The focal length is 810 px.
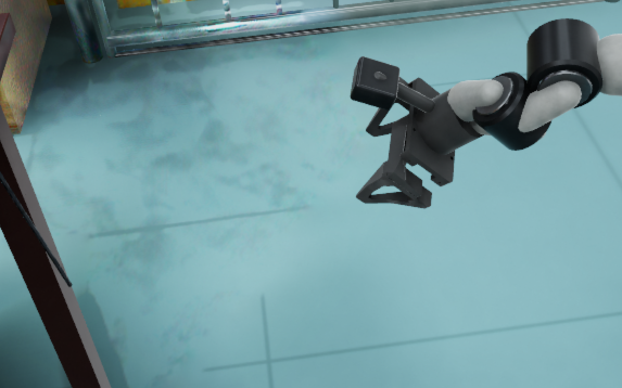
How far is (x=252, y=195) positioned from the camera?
180.6 centimetres

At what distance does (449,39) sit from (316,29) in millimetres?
377

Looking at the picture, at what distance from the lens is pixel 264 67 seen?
2194 mm

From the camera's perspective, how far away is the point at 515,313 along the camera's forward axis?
1.51 meters

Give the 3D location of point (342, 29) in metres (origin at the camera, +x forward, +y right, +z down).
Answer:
(2.310, 0.090, -0.467)

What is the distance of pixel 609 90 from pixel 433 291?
903 mm

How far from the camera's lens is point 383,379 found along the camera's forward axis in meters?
1.42

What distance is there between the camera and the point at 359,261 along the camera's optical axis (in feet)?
5.36

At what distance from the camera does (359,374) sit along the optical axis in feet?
4.69

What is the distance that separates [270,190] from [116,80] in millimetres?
644

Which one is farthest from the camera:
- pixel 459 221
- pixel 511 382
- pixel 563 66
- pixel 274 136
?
pixel 274 136

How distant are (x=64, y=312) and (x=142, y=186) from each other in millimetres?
786

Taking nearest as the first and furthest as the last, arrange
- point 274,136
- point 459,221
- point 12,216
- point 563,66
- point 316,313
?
point 563,66, point 12,216, point 316,313, point 459,221, point 274,136

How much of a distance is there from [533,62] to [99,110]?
1571 millimetres

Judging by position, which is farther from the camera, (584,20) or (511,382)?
(584,20)

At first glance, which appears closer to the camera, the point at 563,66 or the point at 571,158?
the point at 563,66

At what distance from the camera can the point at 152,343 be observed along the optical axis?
1512 millimetres

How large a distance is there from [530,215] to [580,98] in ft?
3.42

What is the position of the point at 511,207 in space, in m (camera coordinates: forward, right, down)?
(1.726, 0.429, 0.029)

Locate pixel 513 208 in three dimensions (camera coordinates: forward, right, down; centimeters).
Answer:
(172.3, 43.3, 3.1)

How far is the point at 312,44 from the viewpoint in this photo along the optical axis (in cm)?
226.6

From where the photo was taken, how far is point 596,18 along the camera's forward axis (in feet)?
7.48

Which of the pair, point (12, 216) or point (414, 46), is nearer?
point (12, 216)
